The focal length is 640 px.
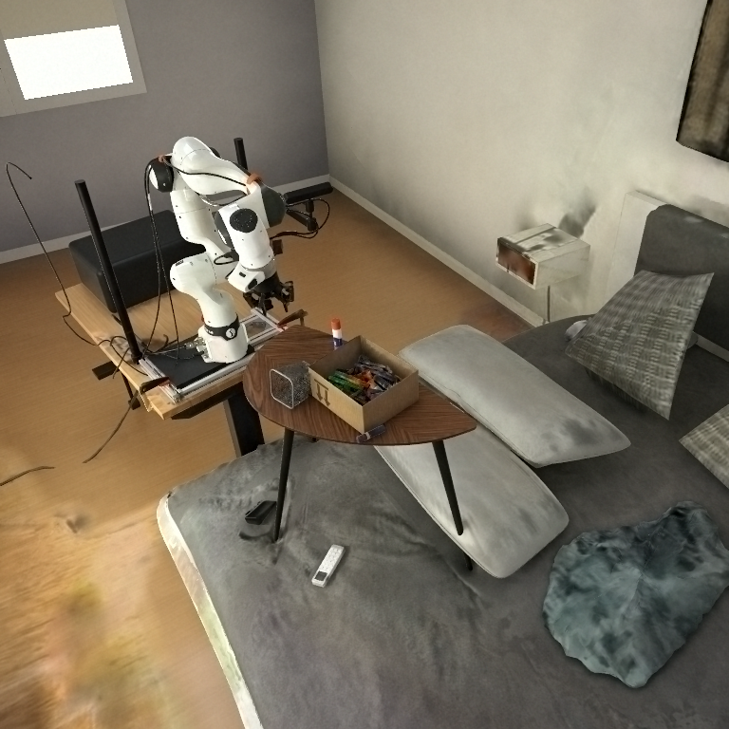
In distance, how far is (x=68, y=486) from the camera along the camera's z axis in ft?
9.484

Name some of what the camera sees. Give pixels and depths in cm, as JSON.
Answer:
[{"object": "cushion", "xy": [647, 372], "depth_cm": 218.9}, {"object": "grey pillow", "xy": [496, 373], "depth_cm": 216.3}, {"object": "brown cardboard box", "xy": [336, 399], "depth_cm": 168.0}, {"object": "mesh basket", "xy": [305, 368], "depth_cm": 177.8}, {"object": "white remote", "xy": [332, 557], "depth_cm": 192.1}, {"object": "blue cloth", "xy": [683, 565], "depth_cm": 178.4}]

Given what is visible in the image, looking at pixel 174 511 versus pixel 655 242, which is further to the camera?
pixel 655 242

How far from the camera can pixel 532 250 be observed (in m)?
3.133

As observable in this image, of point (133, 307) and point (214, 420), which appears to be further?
point (214, 420)

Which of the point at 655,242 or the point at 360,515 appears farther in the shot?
the point at 655,242

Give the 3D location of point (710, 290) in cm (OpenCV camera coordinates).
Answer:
(127.6, -27.1, 235.6)

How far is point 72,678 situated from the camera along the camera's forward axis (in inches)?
85.48

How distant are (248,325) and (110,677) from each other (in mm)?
1314

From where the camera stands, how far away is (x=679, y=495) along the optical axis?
2.041m

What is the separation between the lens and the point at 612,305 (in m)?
2.431

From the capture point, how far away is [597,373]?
2.367 meters

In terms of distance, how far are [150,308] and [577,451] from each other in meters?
1.755

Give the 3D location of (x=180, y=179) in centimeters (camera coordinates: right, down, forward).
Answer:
(-53.4, -53.7, 185.8)

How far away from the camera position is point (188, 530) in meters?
2.097

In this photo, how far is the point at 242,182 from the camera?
1.701 meters

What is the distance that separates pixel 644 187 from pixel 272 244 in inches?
72.39

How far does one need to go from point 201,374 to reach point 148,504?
909 millimetres
